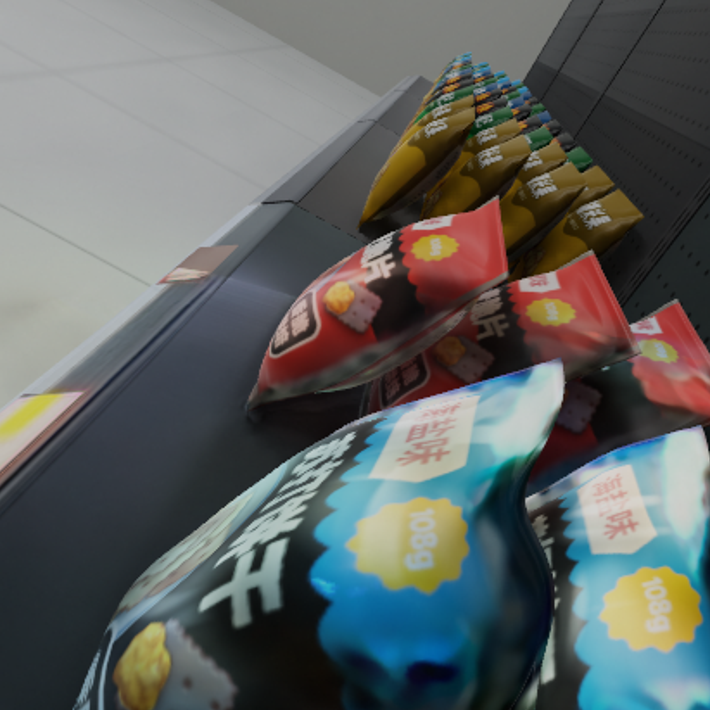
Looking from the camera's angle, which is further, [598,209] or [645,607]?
[598,209]

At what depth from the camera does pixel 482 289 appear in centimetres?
34.9

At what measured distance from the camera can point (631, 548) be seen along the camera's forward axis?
191 mm

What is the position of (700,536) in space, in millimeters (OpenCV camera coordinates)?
(100, 52, 206)

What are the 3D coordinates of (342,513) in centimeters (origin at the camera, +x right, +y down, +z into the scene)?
(-0.3, 3.4, 15.3)

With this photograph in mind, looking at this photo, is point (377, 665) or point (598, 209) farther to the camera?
point (598, 209)

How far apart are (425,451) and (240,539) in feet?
0.166

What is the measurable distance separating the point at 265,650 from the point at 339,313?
0.826 ft

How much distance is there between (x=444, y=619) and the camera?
0.462ft

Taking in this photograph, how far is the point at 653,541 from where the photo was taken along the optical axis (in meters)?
0.194

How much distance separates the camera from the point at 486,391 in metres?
0.223

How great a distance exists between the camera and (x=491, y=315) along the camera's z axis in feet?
1.301

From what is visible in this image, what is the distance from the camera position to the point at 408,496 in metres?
0.158

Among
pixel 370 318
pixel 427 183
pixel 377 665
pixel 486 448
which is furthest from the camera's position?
pixel 427 183

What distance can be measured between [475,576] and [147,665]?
0.081 metres

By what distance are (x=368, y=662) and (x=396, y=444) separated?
0.059 meters

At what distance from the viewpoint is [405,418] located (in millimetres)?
204
